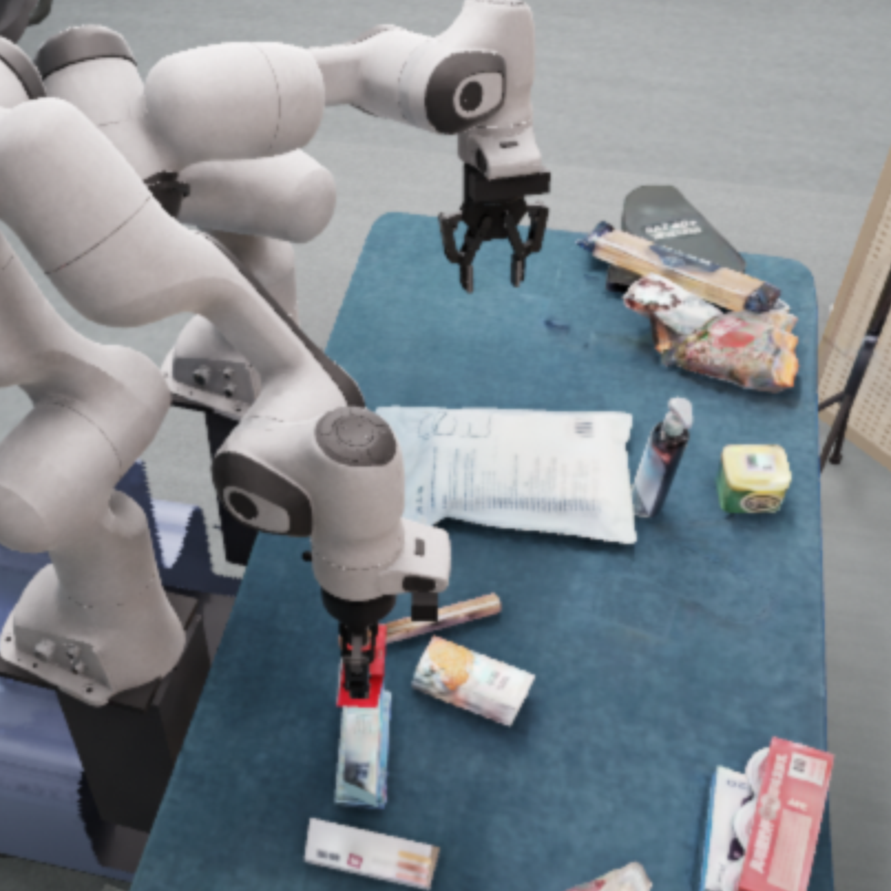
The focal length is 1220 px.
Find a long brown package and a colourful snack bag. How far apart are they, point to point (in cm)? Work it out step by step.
Long brown package: pixel (686, 268), depth ~ 183.8 cm
Colourful snack bag: pixel (743, 350), depth ~ 172.4 cm
Difference in the image plane ~ 15.2 cm
Depth difference = 183.8 - 172.4 = 11.4 cm
Total distance = sqrt(difference in the image plane**2 + depth difference**2) = sqrt(15.2**2 + 11.4**2) = 19.0 cm
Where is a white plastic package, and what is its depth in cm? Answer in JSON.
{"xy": [591, 491], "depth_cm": 155.7}
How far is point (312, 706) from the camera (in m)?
1.42
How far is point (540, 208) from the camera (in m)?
1.51
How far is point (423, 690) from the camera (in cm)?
142.1
